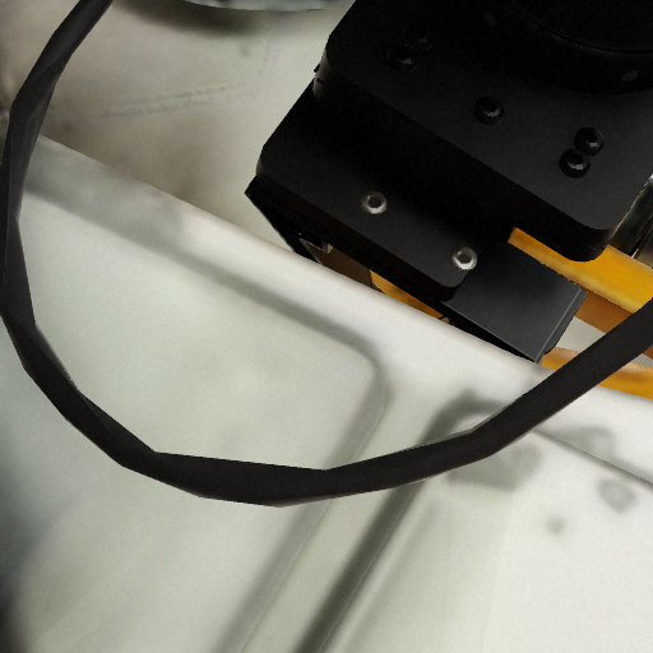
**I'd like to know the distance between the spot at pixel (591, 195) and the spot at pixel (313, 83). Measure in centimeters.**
6.2

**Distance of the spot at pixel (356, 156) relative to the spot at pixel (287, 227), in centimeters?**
2.9

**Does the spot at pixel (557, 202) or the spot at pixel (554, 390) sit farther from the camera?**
spot at pixel (557, 202)

